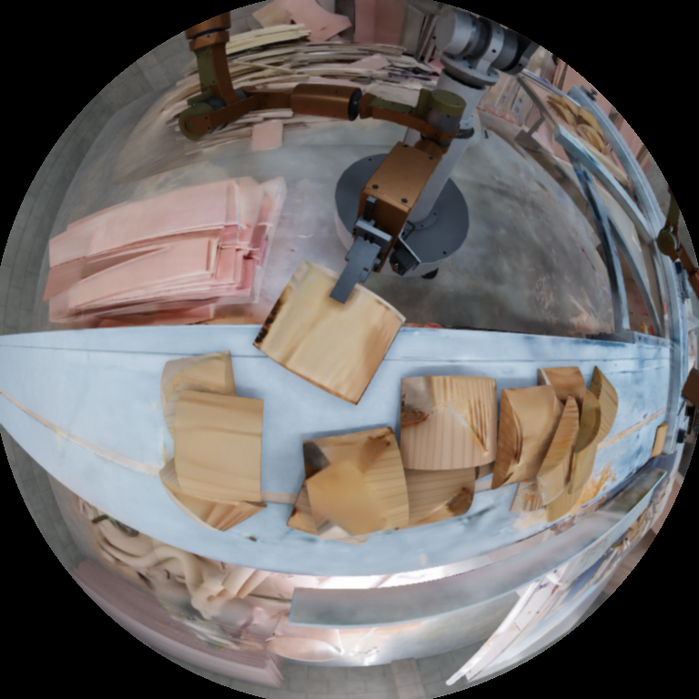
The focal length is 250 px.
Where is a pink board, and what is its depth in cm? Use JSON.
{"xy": [164, 220], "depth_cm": 78.4}
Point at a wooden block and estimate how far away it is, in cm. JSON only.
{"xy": [333, 329], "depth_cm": 23.3}
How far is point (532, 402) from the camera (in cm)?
23.2
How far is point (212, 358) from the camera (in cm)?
25.4
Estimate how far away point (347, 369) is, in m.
0.238
